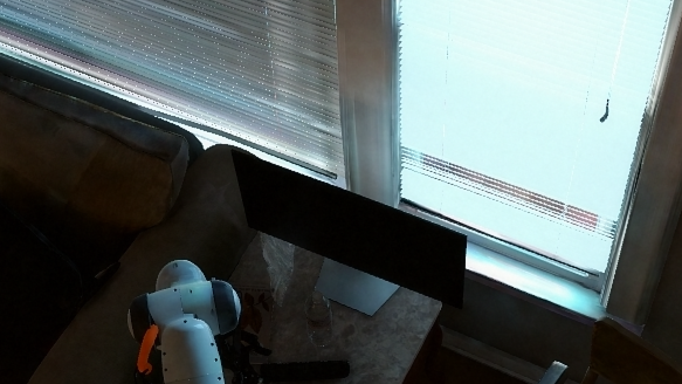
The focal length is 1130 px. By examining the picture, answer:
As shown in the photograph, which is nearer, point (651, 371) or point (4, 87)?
point (651, 371)

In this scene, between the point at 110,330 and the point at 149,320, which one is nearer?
the point at 149,320

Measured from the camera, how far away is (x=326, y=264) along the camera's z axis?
3044 mm

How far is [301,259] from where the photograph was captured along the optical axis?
3061 mm

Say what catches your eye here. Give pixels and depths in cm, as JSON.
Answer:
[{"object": "black monitor", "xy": [385, 237], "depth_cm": 271.8}, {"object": "clear plastic water bottle", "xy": [317, 317], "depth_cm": 277.9}, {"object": "dark pillow", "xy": [54, 289], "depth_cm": 281.2}, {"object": "black remote control", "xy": [335, 368], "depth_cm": 282.4}]

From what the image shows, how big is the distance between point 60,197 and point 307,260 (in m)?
0.68

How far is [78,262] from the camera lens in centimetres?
309.5

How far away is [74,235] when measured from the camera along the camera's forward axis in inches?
119.76

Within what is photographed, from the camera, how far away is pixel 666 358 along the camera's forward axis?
8.123ft

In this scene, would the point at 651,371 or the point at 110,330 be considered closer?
the point at 651,371

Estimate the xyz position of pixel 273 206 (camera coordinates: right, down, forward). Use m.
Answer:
(-0.171, 0.037, 2.851)

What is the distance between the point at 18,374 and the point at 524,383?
1471mm

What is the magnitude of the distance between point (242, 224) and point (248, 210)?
0.352 ft

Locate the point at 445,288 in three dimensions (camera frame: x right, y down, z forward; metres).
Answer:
(0.255, 0.237, 2.790)

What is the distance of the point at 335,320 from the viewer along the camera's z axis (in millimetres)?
2943

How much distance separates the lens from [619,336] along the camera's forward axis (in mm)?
2511

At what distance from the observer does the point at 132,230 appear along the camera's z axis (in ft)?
9.80

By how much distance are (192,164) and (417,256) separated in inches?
30.04
